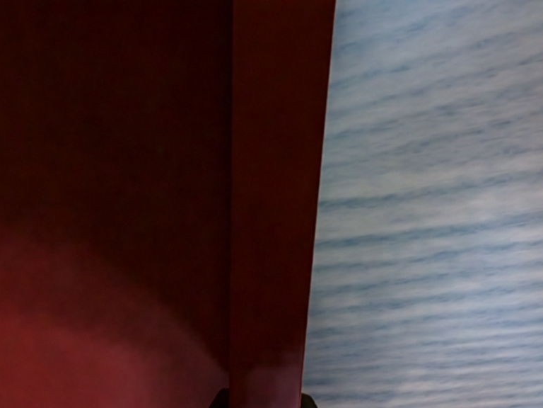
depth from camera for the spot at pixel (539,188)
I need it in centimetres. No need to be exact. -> Roughly 10 centimeters.
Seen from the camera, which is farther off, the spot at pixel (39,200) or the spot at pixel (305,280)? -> The spot at pixel (39,200).
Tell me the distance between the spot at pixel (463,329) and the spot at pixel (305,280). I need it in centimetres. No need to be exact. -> Roughly 8 centimeters.
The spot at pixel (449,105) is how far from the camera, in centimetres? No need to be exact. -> Roughly 10 centimeters.
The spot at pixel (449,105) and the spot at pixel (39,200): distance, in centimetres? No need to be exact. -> Roughly 8 centimeters.
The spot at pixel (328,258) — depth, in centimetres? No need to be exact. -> Roughly 11 centimeters.
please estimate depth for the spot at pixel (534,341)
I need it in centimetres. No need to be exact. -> Roughly 12 centimeters.
